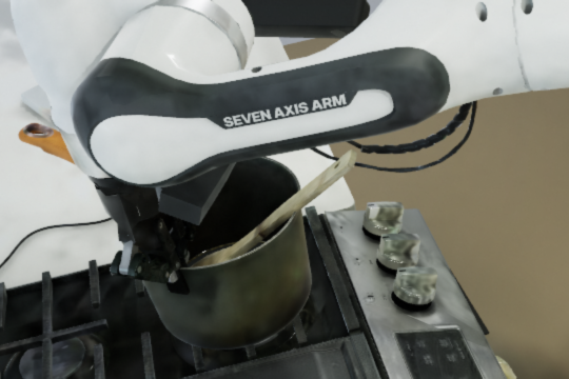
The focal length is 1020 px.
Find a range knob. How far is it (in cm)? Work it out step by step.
Position in the image: (405, 247)
Edges: (377, 251), (418, 251)
Size in the image = 418 − 377 = 41 px
Physical size ≈ 5.2 cm
Depth = focal length × physical size ÷ size in the image = 1020 × 5.2 ÷ 41 = 129.4 cm
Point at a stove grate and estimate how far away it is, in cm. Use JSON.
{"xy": [22, 345], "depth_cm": 123.1}
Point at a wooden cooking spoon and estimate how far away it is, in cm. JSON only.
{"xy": [290, 208], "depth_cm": 100.9}
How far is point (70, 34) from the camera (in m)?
0.756
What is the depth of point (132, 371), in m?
1.239
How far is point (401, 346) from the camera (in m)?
1.174
